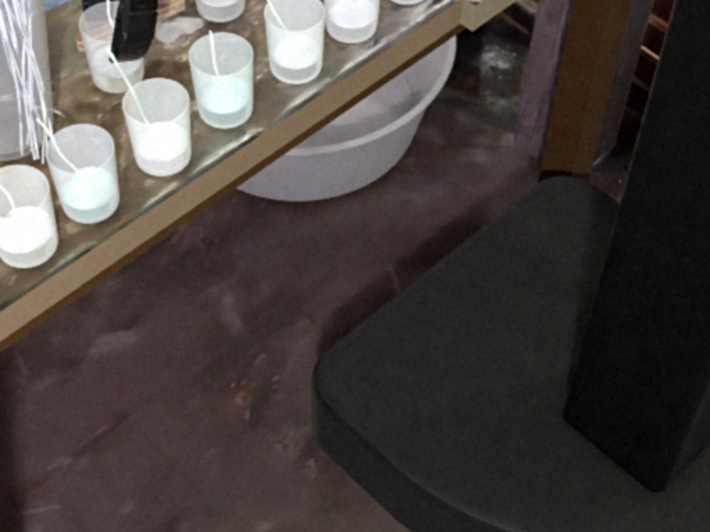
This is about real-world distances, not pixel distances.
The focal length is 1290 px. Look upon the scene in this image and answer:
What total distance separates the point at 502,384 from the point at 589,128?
46.9 cm

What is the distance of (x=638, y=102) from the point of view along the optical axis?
2.36 metres

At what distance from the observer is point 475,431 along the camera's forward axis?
5.665ft

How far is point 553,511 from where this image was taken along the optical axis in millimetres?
1659

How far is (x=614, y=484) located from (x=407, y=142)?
836 millimetres

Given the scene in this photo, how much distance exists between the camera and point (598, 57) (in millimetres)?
1861

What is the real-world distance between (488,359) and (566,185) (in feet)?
1.15

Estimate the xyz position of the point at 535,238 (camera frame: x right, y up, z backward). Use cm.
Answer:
(26.9, 4.2, -192.7)

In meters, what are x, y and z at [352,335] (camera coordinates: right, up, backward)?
(-0.004, -0.097, -1.817)

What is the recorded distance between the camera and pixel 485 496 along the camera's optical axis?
1.67m

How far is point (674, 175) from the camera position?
51.03 inches

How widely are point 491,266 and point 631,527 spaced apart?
0.43m

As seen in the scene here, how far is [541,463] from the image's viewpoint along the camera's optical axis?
1.70 meters

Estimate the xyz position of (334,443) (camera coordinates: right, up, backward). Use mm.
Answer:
(-29, -245, -1803)

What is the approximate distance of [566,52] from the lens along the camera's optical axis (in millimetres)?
1904

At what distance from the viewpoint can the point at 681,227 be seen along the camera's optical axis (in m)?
1.33
